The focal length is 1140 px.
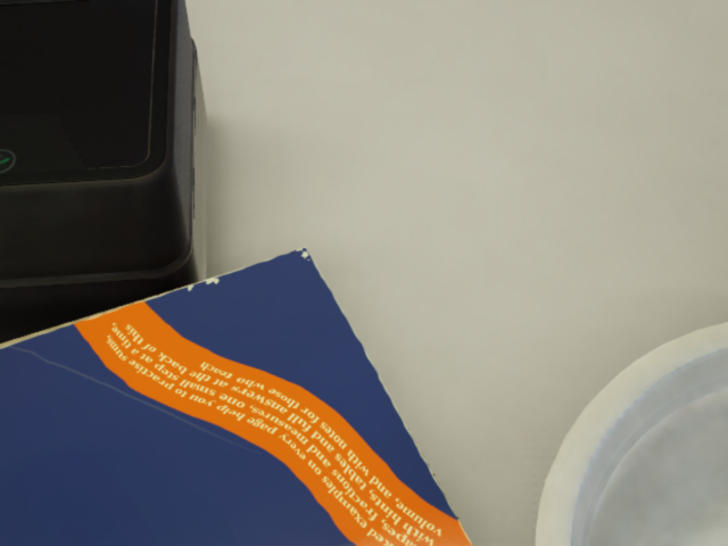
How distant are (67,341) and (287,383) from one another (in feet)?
0.20

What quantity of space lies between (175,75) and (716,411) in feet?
0.60

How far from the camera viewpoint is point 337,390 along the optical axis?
29.6 cm

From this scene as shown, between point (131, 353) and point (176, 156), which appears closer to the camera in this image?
point (131, 353)

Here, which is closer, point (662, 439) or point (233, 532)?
point (233, 532)

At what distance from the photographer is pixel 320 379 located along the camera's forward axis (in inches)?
11.74

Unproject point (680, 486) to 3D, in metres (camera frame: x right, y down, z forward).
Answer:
(0.085, 0.057, 0.306)

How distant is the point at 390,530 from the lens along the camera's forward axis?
0.888 feet

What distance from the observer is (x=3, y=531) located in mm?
268

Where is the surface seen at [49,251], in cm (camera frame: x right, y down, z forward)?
(-9.0, -0.6, 32.8)

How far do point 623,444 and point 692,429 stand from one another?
3.3 cm

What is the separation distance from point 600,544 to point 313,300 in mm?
99

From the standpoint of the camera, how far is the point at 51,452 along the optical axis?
0.927 ft

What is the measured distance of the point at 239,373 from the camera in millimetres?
299

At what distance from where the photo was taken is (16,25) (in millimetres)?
358

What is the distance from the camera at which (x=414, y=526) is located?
0.27m

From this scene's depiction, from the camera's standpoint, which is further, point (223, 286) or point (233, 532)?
point (223, 286)

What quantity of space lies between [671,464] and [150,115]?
17.5 cm

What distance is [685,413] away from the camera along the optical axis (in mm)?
297

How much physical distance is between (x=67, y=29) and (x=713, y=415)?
0.736 ft

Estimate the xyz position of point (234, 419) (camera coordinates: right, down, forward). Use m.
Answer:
(-0.033, 0.037, 0.290)

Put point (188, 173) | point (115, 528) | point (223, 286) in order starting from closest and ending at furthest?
point (115, 528), point (223, 286), point (188, 173)

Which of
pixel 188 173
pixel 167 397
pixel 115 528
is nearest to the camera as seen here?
pixel 115 528
